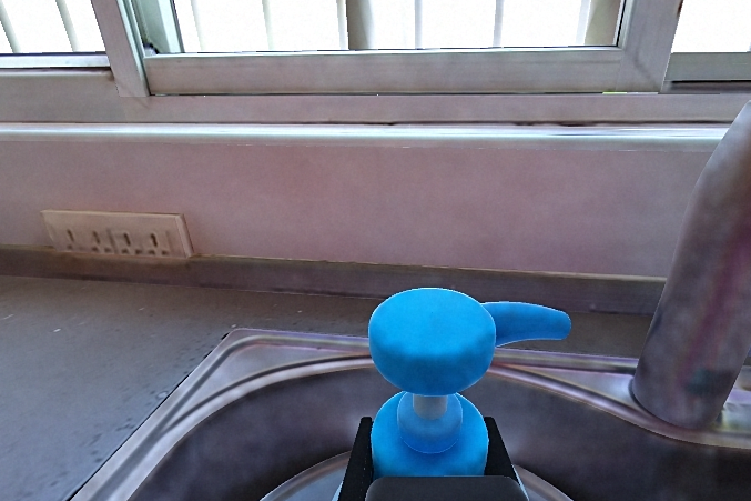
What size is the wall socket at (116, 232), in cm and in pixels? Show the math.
Actual size ≈ 18.6 cm
Edge pixels: (46, 229), (189, 236)
Apparent size = √((189 - 46)² + (236 - 229)²) = 143 px
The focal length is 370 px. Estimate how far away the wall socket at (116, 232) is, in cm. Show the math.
Distance = focal length × actual size / apparent size = 370 × 18.6 / 143 = 48.1 cm
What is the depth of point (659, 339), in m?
0.263
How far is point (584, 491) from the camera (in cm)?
31.2
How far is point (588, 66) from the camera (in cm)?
42.8
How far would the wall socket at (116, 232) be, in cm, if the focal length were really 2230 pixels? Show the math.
Distance = focal length × actual size / apparent size = 2230 × 18.6 / 143 = 290.1 cm
